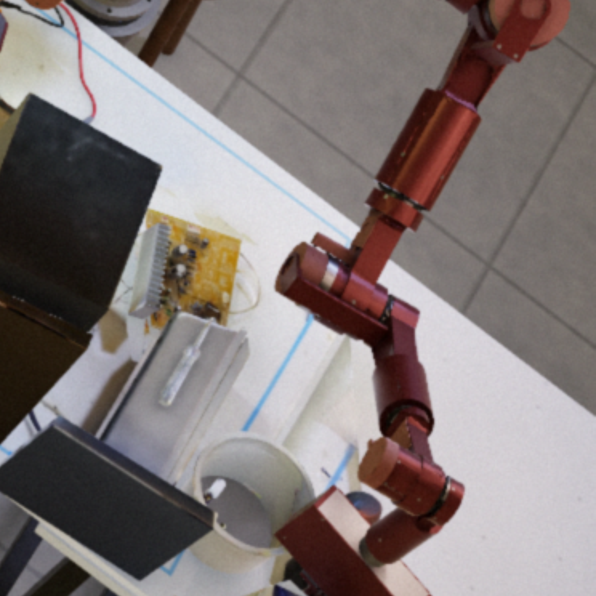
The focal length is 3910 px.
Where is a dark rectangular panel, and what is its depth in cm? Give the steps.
Position in the image: (148, 519)
Endpoints: (21, 446), (183, 551)
Apparent size = √((183 − 21)² + (551 − 446)²) = 193 px
Actual size ≈ 21.0 cm
Depth = focal length × actual size ÷ apparent size = 3910 × 21.0 ÷ 193 = 425.4 cm
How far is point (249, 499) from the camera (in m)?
4.403
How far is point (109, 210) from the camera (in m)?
4.217
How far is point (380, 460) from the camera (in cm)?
405.9
